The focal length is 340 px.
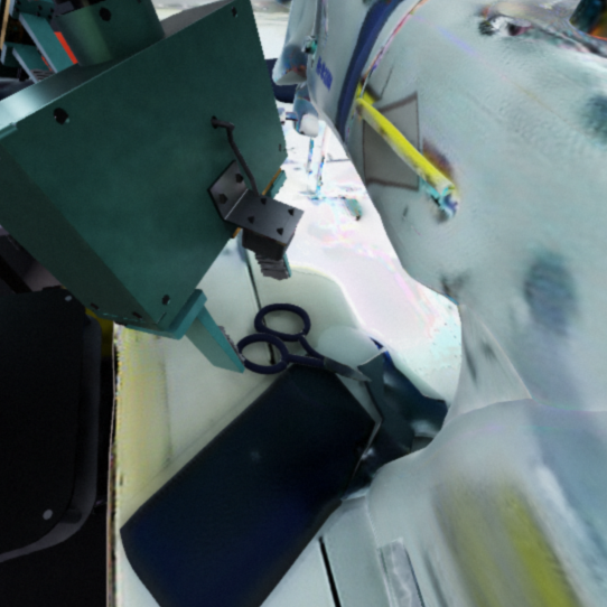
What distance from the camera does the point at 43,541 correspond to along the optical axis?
58.5 cm

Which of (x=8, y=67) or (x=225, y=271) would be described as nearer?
(x=225, y=271)

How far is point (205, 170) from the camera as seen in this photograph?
0.155 m

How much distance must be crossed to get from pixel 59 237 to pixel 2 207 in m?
0.021

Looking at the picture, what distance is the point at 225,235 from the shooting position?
0.176 m

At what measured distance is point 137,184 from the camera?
122 millimetres

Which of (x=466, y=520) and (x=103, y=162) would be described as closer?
(x=103, y=162)

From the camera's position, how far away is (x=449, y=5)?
0.130 meters

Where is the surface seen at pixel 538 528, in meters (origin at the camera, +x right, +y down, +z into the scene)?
(0.068, 0.065, 0.106)

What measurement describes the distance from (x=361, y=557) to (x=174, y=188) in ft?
0.800

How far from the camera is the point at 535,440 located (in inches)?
4.09

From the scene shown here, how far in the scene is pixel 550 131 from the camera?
9.2 cm

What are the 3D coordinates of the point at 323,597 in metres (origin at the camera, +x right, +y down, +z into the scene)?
(0.011, 0.175, 0.214)

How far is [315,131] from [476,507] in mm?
256

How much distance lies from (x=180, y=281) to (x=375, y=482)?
18.5cm

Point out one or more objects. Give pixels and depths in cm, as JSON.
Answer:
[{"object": "dark rag", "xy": [400, 417], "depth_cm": 27.2}, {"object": "thin yellow stick", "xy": [410, 152], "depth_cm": 13.5}, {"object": "black fabric pouch", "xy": [176, 543], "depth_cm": 21.0}, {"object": "scissors", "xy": [279, 337], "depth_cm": 29.0}]

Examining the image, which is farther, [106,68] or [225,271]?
[225,271]

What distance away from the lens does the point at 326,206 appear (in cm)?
40.4
